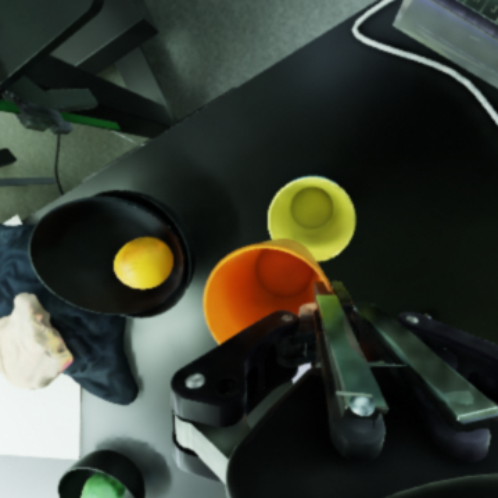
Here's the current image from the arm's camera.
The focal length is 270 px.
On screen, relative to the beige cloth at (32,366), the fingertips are higher.
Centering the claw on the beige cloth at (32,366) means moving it 35.6 centimeters left and 17.3 centimeters down.
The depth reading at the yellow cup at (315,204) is 30.9 centimeters.
